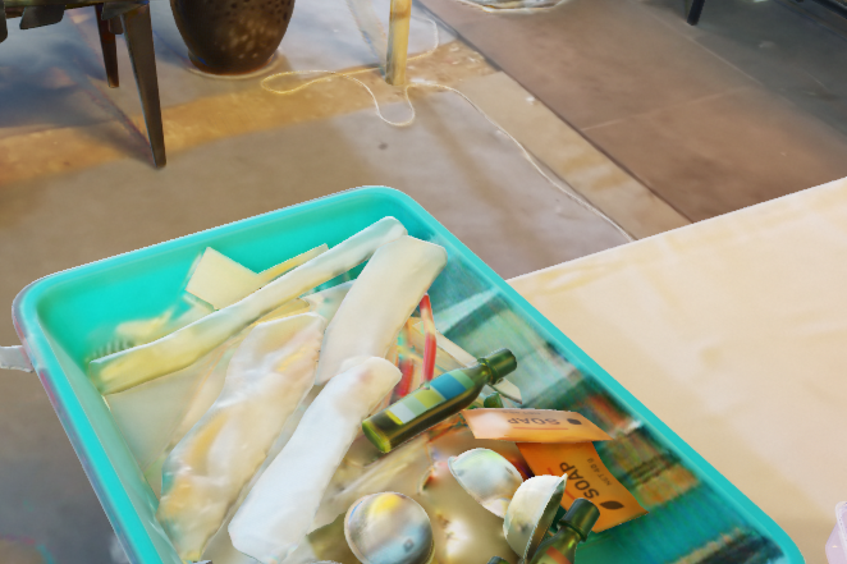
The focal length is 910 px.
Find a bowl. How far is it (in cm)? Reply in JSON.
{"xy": [404, 540], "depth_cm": 52.5}
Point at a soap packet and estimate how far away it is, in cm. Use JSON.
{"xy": [511, 427], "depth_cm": 58.1}
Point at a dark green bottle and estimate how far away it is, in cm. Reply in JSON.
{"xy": [463, 385], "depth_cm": 60.0}
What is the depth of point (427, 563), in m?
0.542
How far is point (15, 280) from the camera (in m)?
1.835
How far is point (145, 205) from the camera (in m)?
2.043
